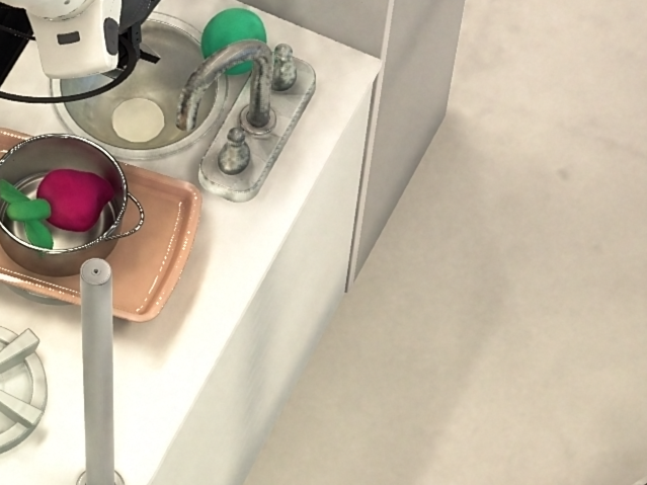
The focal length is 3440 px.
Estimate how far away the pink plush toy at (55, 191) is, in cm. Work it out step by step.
Actual size ≈ 5.7 cm
Endpoints: (51, 169), (63, 230)
Apparent size = √((63 − 51)² + (230 − 169)²) = 62 px
Distance from the camera = focal length × actual size / apparent size = 3440 × 5.7 / 62 = 316.3 cm
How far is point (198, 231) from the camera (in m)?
3.098
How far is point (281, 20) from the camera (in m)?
3.216
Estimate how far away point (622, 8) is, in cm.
376.0
